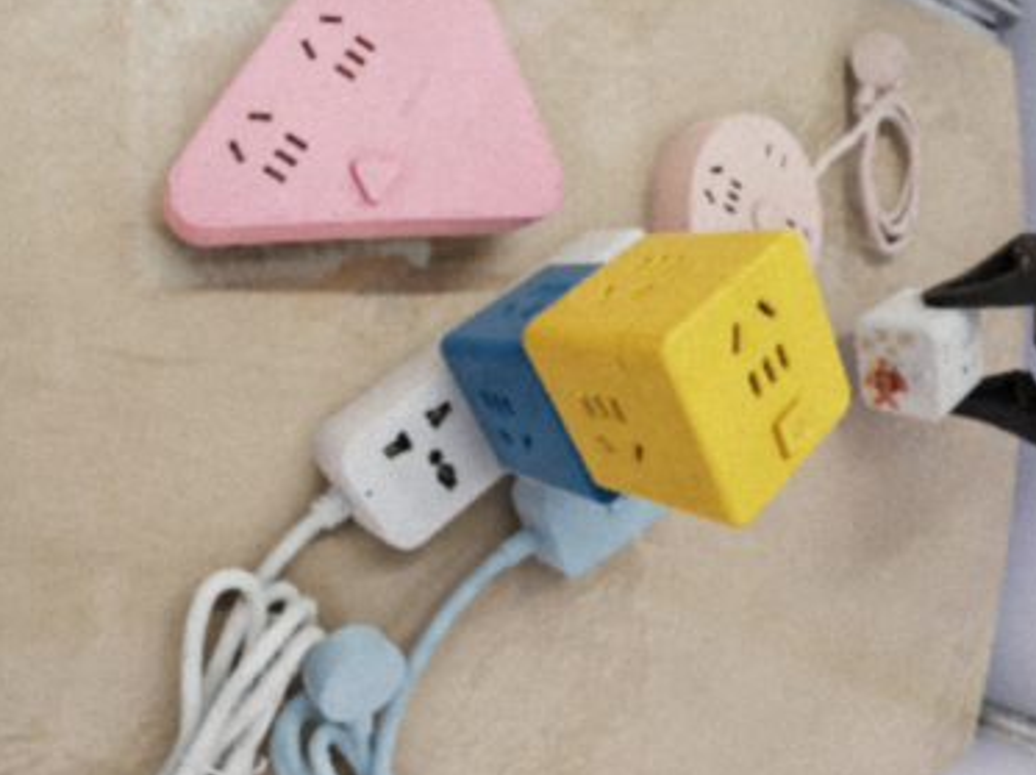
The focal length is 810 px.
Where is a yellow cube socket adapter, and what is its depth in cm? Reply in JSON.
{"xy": [659, 409], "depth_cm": 19.3}
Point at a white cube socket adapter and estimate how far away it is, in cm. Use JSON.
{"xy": [915, 381], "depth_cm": 40.1}
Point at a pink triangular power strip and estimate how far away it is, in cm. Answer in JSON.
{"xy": [440, 104], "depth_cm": 25.9}
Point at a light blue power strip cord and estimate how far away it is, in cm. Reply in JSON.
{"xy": [495, 562], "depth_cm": 32.2}
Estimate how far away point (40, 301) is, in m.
0.231
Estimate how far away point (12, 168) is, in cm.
21.9
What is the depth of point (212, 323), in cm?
26.5
